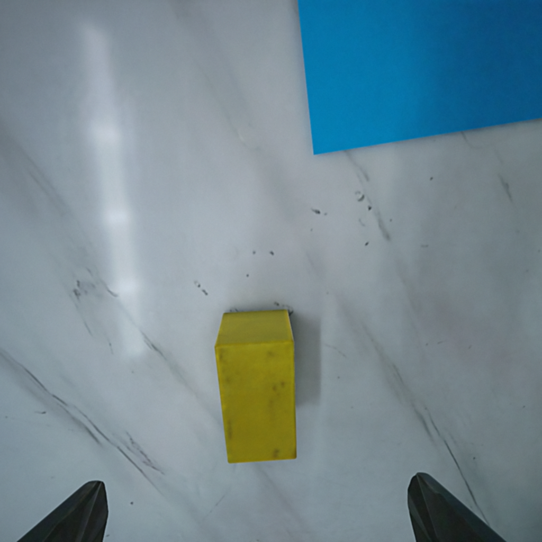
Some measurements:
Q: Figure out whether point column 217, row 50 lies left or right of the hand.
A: The answer is left.
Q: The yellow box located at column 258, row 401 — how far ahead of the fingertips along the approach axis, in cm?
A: The yellow box located at column 258, row 401: 3.6 centimeters.
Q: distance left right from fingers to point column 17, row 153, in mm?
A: I'd say 92 millimeters to the left.
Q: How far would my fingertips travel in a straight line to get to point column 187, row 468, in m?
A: approx 0.102 meters
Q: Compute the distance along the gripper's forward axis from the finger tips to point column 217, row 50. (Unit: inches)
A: 2.5 inches from the fingertips.
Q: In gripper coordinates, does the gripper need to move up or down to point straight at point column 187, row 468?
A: Move down.
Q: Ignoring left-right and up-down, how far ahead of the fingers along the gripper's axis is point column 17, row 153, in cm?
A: Point column 17, row 153 is 6.4 centimeters ahead.
